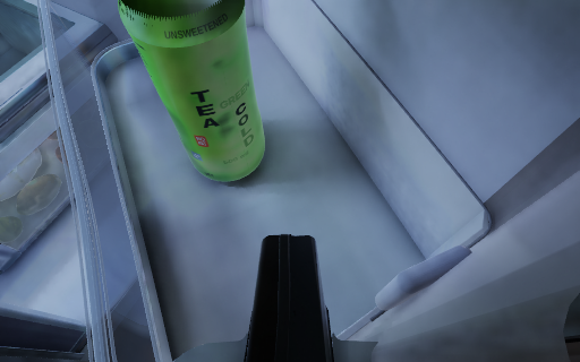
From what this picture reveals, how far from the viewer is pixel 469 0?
0.146 meters

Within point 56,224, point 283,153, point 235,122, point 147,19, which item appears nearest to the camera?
point 147,19

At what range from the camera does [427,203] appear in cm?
23.6

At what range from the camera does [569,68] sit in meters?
0.120

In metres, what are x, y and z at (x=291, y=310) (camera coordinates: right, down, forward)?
(0.000, 0.020, 0.054)

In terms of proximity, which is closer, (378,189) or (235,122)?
(235,122)

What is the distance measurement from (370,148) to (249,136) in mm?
97

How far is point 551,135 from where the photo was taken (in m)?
0.136

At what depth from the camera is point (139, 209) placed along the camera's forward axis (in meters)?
0.293

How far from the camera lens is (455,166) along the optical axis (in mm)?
197

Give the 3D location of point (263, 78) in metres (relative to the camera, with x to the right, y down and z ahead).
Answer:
(-0.027, -0.105, 0.360)

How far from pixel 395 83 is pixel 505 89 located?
0.078 m

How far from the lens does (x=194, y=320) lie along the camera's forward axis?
0.826 feet

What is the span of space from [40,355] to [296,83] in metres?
0.450

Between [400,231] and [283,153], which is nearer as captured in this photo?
[400,231]

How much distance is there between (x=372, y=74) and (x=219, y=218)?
16.1cm

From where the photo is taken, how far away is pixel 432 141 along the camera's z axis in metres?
0.206
